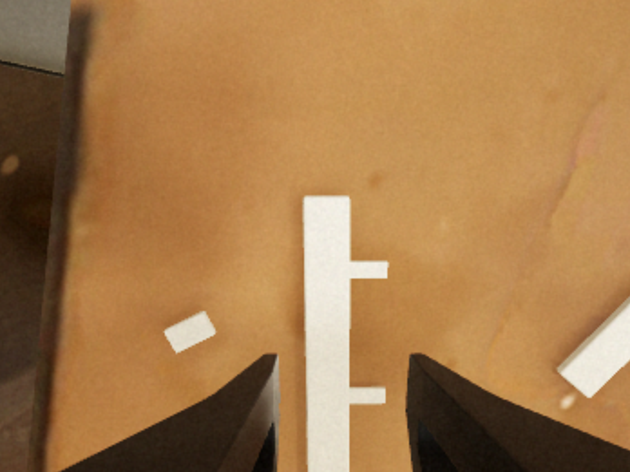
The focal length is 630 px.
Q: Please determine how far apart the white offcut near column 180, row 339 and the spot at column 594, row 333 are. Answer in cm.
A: 10.9
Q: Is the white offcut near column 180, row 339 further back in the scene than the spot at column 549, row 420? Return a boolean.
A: true
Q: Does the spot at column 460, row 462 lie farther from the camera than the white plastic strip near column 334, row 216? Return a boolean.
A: false
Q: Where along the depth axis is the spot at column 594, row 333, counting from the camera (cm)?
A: 16.4
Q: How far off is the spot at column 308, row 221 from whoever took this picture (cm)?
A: 15.7
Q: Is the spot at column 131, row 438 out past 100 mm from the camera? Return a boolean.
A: false
